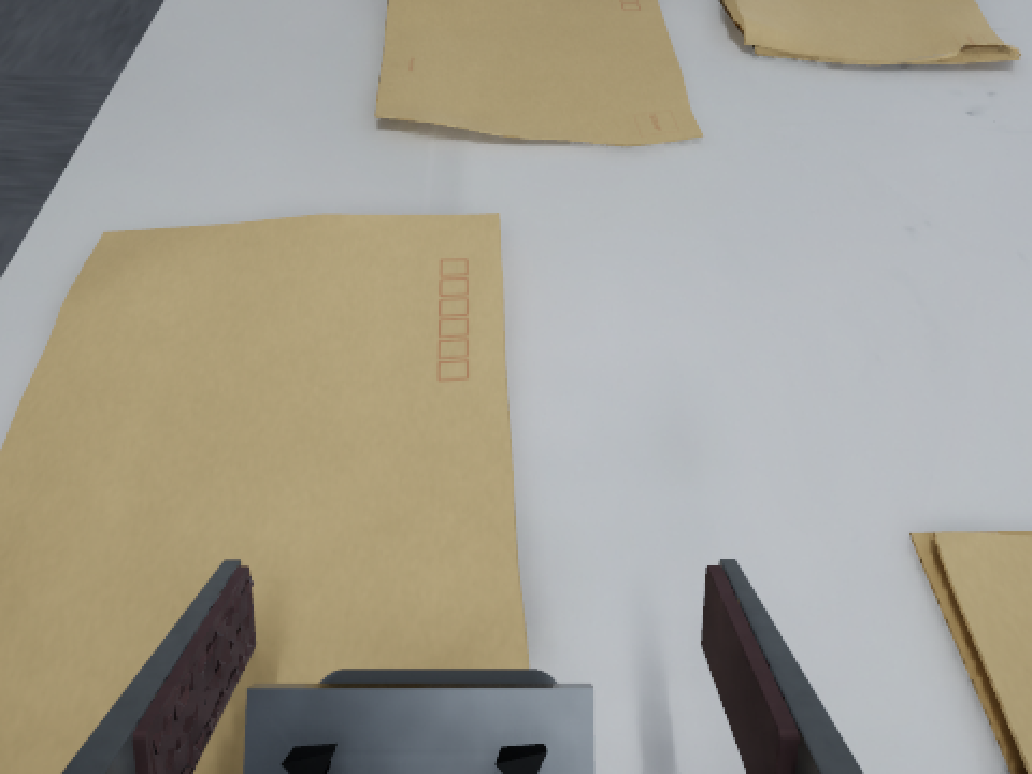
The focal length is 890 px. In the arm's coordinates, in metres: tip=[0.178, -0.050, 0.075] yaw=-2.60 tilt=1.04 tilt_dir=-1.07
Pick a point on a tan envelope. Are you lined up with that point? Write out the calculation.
Tan envelope: at (949, 605)
Going straight down, the gripper lands at: (473, 707)
Error right in the image ≈ 0.140 m
Error up in the image ≈ 0.038 m
Image right, in the arm's axes = (cos(yaw), sin(yaw)) = (cos(-2.60), sin(-2.60)) = (-0.857, -0.516)
Image up, in the arm's axes = (-sin(yaw), cos(yaw)) = (0.516, -0.857)
Move = error right * image right + error up * image up = 0.140 * (-0.857, -0.516) + 0.038 * (0.516, -0.857) = (-0.100, -0.105) m
Goal = tip + move = (0.178, -0.050) + (-0.100, -0.105) = (0.078, -0.155) m
Length of the move = sqrt((-0.100)^2 + (-0.105)^2) = 0.145 m
Lined up (within 0.02 m)? 0.145 >= 0.02, so no
